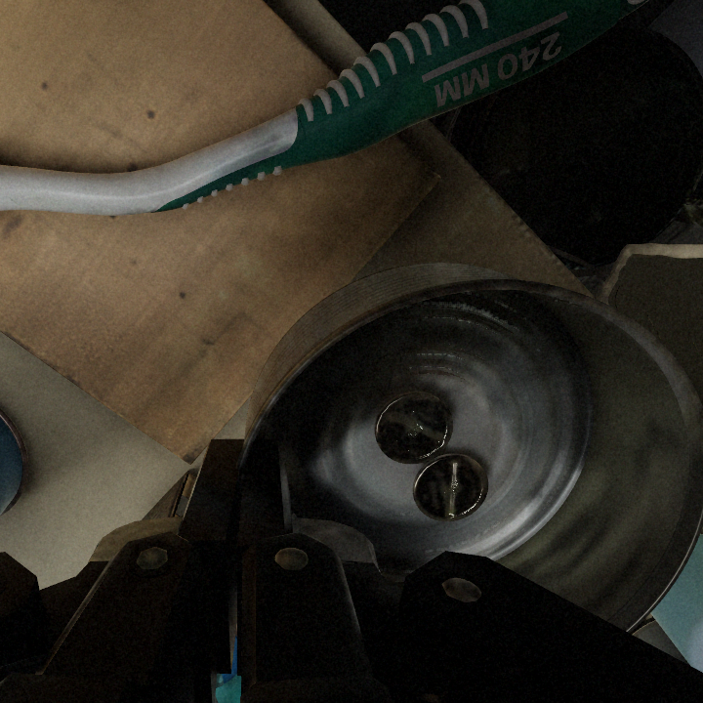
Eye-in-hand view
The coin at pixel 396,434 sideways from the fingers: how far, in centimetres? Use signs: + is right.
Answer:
3.3
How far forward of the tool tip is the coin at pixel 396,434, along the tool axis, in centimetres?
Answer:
1.6
